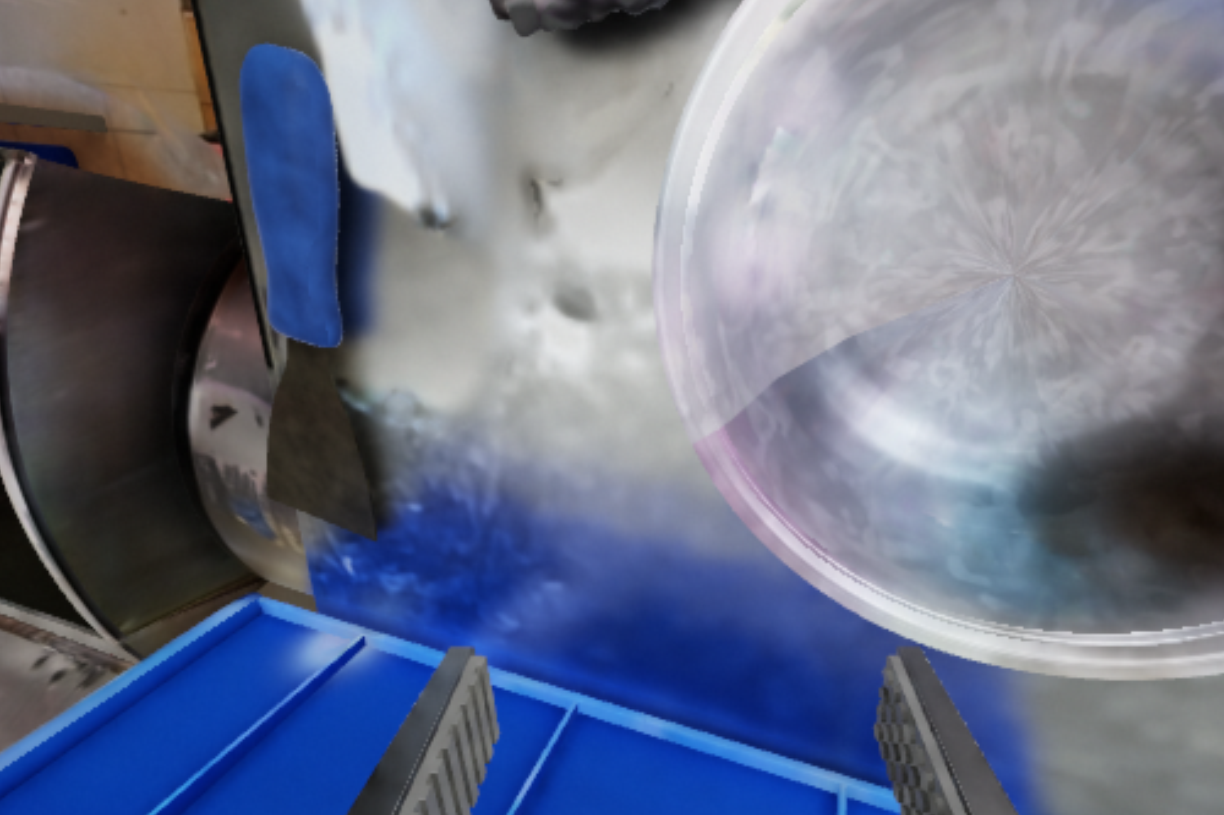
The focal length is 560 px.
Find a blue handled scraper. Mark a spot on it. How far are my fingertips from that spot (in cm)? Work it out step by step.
Where the fingertips would meet: pixel (686, 651), depth: about 12.6 cm
Blue handled scraper: pixel (287, 167), depth: about 19.4 cm
Ahead = object depth - fingertip depth = 19.4 - 12.6 = 6.8 cm
Right of the fingertips: about -13.9 cm
Down from the fingertips: about -13.5 cm
Total distance = sqrt(ahead^2 + right^2 + down^2) = sqrt(6.8^2 + (-13.9)^2 + (-13.5)^2) = 20.5 cm
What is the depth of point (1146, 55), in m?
0.131
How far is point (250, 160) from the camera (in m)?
0.198
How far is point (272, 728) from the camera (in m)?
0.244
